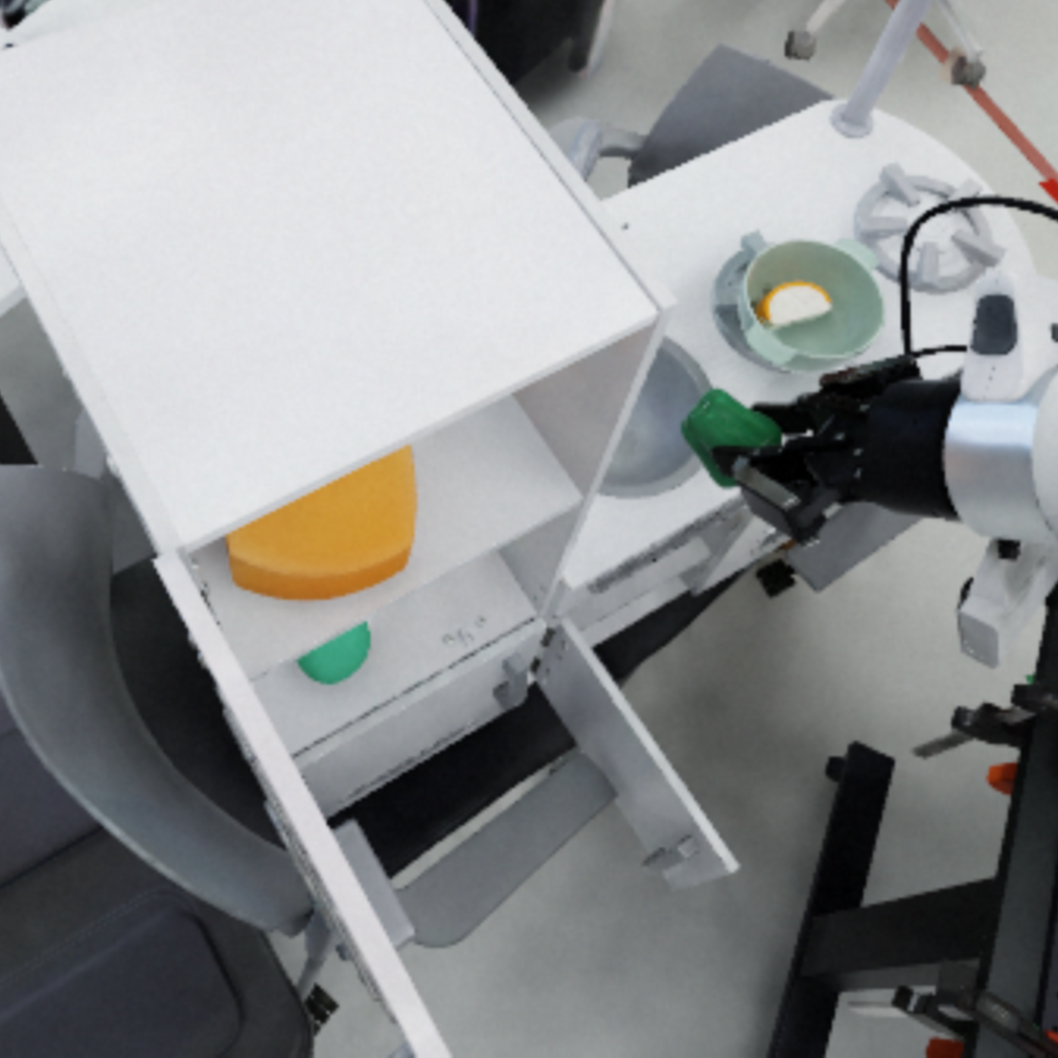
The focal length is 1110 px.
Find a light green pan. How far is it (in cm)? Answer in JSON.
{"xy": [842, 265], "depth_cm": 93.6}
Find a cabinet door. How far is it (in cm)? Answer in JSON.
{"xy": [378, 937], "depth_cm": 34.8}
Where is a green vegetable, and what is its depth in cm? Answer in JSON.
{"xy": [704, 419], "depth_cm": 69.3}
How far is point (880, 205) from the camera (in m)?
1.05
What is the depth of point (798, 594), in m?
1.83
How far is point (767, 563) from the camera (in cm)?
184.9
